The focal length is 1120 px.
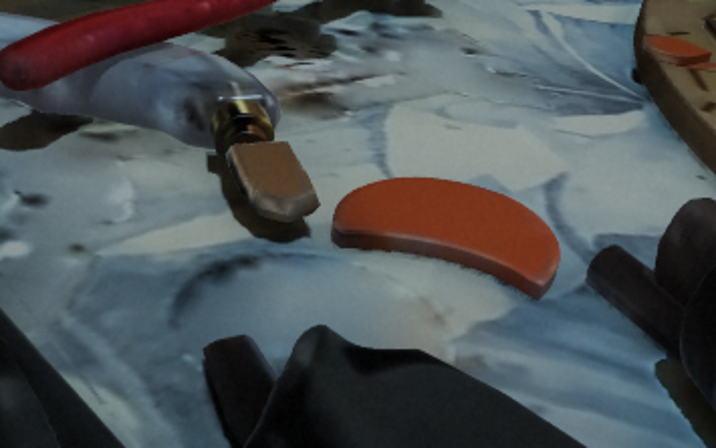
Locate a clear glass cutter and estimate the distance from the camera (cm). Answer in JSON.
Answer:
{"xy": [230, 105], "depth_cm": 25.9}

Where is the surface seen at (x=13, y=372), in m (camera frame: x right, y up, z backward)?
(-0.052, -0.022, -0.169)

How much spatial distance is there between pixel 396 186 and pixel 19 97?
0.10m

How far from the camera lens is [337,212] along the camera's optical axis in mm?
244

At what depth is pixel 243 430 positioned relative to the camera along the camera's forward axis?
0.18 meters

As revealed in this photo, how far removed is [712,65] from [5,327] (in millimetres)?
255

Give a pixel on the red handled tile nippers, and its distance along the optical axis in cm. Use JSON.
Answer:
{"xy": [39, 59], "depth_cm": 24.4}

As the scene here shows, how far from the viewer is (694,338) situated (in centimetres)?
20.2

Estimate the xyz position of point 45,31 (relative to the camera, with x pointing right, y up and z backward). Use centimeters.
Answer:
(-7.1, 4.4, -25.6)

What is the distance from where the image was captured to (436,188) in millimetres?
261

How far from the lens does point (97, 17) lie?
267 mm

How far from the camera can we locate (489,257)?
0.776 feet

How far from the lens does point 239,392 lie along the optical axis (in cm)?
18.3

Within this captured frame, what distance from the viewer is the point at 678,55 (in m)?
0.35

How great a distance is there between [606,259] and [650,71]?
135mm
